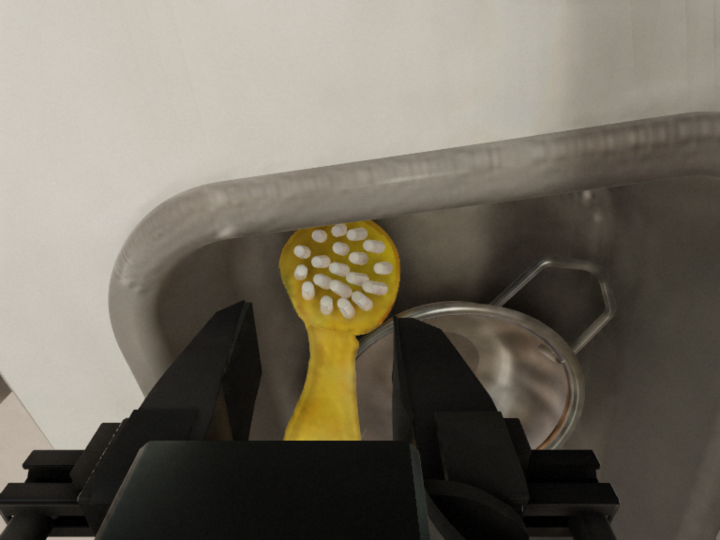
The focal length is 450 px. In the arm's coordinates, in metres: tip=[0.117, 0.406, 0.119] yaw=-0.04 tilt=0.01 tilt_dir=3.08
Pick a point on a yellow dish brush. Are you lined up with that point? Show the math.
Yellow dish brush: pixel (356, 278)
Going straight down, the gripper lands at: (336, 273)
Error right in the image ≈ 0.006 m
Error up in the image ≈ -0.001 m
Image right, in the arm's axes = (cos(yaw), sin(yaw)) = (cos(-0.04), sin(-0.04)) = (0.999, -0.040)
Image up, in the arm's axes = (-sin(yaw), cos(yaw)) = (0.040, 0.999)
Move = error right × image right + error up × image up = 0.006 × (0.999, -0.040) + (-0.001) × (0.040, 0.999) = (0.006, -0.001) m
Goal = tip + move = (0.117, 0.406) + (0.006, -0.001) = (0.123, 0.405) m
Distance to move = √(0.006² + (-0.001)²) = 0.006 m
Lined up (within 0.02 m)? 0.006 < 0.02, so yes
